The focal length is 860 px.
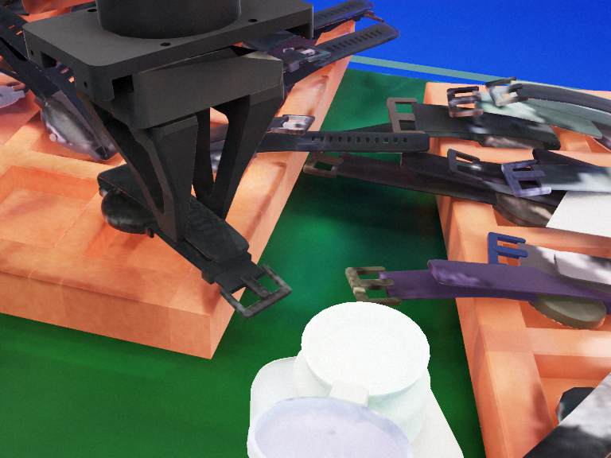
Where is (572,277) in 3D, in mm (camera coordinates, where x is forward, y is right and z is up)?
(396, 123, -23)

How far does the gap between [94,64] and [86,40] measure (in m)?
0.027

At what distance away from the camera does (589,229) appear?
0.422 meters

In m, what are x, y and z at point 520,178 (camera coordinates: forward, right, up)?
(0.441, 0.111, 0.026)

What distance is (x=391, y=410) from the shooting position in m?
0.241

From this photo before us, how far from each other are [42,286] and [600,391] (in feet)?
0.812

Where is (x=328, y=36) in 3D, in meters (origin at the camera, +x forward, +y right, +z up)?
(0.609, 0.017, 0.136)

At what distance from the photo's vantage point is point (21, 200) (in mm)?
463

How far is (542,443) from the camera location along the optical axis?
1.014 feet

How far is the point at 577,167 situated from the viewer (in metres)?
0.453

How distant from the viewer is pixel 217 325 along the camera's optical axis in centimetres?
39.6

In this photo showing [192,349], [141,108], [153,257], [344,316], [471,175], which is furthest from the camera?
[471,175]

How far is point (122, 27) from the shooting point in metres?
0.324

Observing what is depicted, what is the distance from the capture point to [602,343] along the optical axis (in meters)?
0.378

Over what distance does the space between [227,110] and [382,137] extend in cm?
13.8

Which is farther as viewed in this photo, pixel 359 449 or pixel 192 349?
pixel 192 349

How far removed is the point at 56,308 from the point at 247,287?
0.314 feet

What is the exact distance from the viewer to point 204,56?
32.4 cm

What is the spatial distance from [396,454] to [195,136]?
0.169m

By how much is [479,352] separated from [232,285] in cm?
11.3

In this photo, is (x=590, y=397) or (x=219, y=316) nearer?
(x=590, y=397)

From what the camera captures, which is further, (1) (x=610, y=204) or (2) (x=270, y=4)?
(1) (x=610, y=204)

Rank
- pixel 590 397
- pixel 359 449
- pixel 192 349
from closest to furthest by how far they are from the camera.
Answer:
pixel 359 449 < pixel 590 397 < pixel 192 349
